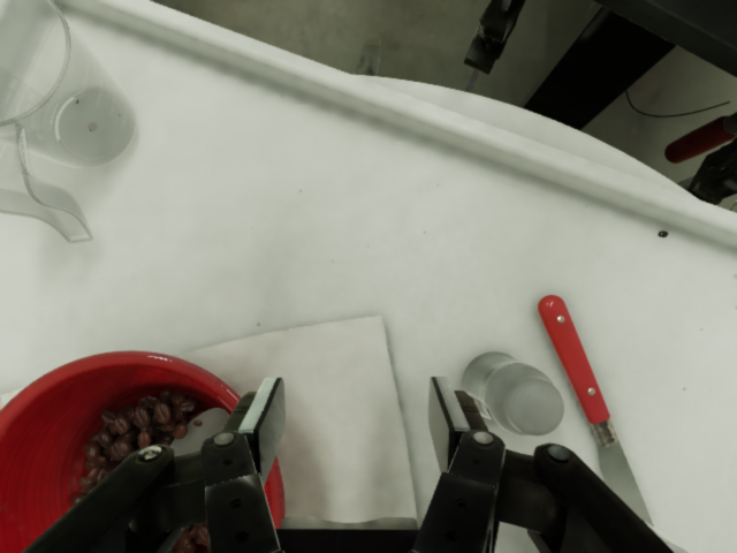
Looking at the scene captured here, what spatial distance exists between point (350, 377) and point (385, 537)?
0.19m

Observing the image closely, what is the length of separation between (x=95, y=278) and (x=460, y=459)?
0.894ft

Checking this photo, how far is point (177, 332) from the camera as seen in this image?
0.918 ft

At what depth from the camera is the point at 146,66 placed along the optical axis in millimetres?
296

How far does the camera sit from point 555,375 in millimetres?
282

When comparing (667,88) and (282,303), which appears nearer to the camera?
(282,303)

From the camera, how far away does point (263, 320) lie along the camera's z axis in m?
0.28

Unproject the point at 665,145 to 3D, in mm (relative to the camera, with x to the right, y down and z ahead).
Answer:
(745, -328, 1062)

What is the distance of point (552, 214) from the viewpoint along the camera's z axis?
0.956 feet

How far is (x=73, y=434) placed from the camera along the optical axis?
0.830 ft

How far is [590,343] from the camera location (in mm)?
284

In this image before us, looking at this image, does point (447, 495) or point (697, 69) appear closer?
point (447, 495)

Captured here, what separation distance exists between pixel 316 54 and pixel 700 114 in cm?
98.5

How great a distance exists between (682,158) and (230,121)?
1.326 ft

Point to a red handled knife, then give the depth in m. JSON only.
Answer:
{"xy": [609, 456], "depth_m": 0.273}

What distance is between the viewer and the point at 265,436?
132 mm

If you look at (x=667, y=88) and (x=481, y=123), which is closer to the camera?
(x=481, y=123)

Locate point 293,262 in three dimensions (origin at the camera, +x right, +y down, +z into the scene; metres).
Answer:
(-0.051, -0.010, 0.285)

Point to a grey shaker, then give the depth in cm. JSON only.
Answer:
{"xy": [484, 379], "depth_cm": 24.8}
